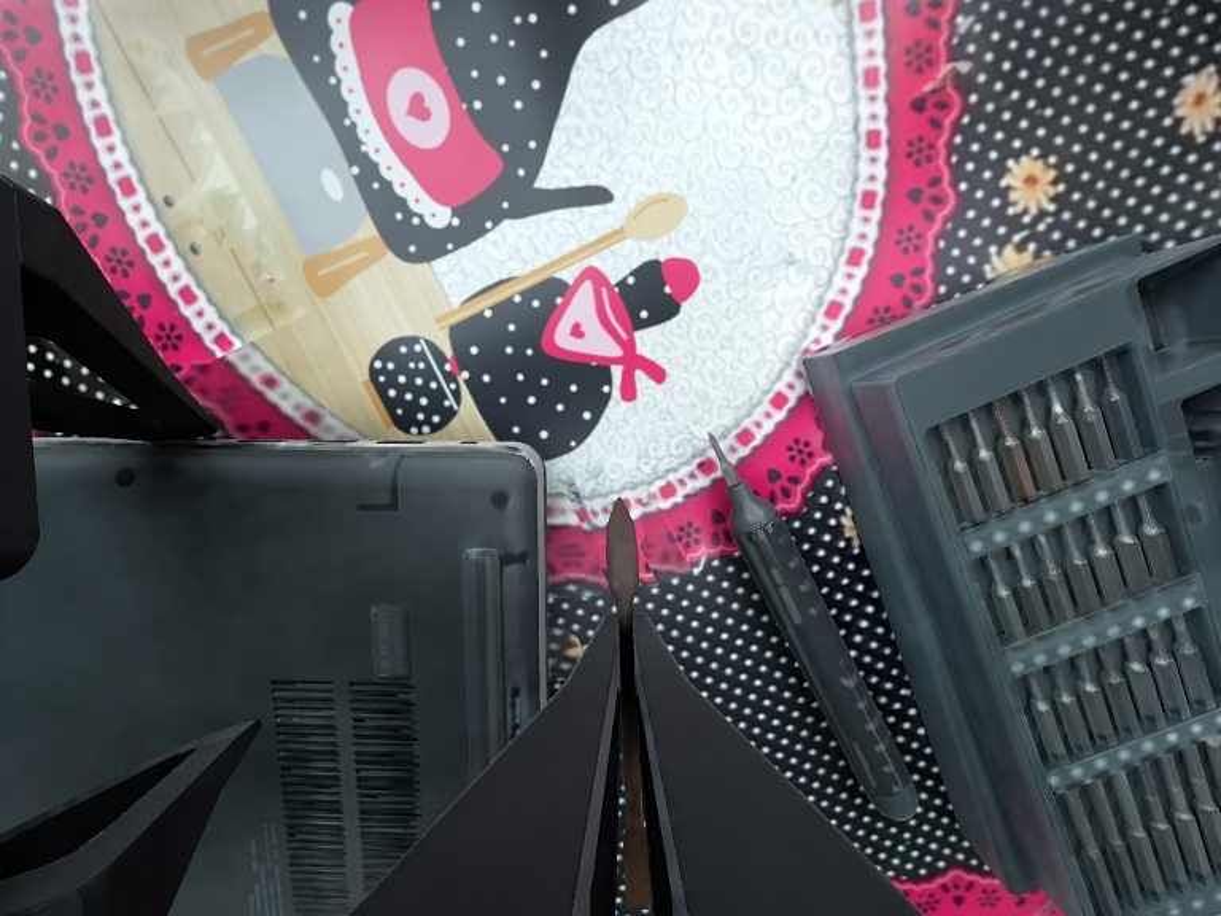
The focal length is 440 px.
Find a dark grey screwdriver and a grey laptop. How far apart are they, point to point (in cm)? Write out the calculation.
Dark grey screwdriver: pixel (797, 608), depth ~ 14.2 cm
Grey laptop: pixel (255, 446), depth ~ 13.5 cm
Difference in the image plane ~ 17.8 cm
Depth difference = 14.2 - 13.5 = 0.7 cm
Straight-line distance = sqrt(difference in the image plane**2 + depth difference**2) = sqrt(17.8**2 + 0.7**2) = 17.8 cm
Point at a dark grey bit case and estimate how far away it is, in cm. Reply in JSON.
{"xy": [964, 756], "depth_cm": 14.3}
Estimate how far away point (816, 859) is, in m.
0.04
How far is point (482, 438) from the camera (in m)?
0.15
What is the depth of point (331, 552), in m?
0.13
